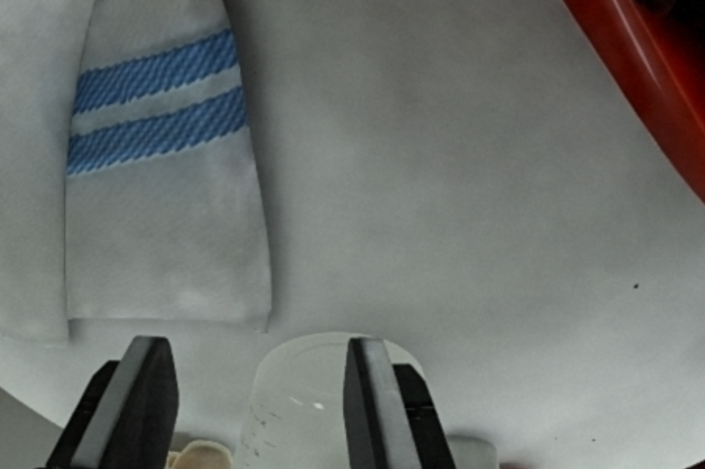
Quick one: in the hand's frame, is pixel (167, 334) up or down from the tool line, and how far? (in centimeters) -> 3.7 centimetres down
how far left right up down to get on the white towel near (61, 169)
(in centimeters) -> 5.5 centimetres to the left, 3.9 centimetres up
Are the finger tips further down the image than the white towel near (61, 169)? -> yes
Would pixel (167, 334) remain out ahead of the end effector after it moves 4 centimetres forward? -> yes
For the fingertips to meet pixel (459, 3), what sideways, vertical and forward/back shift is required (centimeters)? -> 4.0 centimetres to the right, 7.6 centimetres up, 1.3 centimetres forward
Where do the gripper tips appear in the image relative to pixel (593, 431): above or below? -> above
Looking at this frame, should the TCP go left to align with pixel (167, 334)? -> yes
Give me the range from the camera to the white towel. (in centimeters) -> 10.0 centimetres
